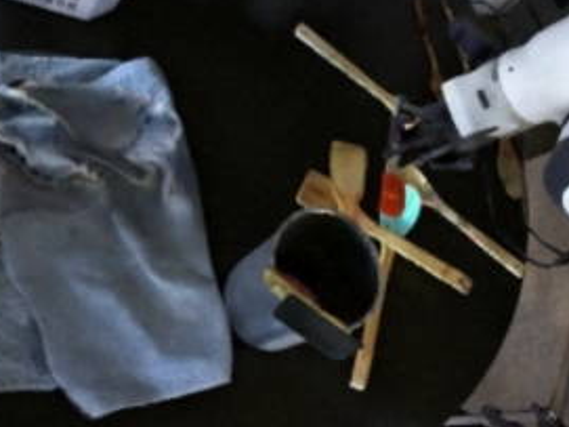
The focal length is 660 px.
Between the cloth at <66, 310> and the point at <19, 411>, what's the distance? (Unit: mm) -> 108 mm
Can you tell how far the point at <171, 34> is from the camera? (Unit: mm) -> 931 mm
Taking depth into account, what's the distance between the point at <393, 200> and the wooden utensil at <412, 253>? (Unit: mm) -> 153 mm
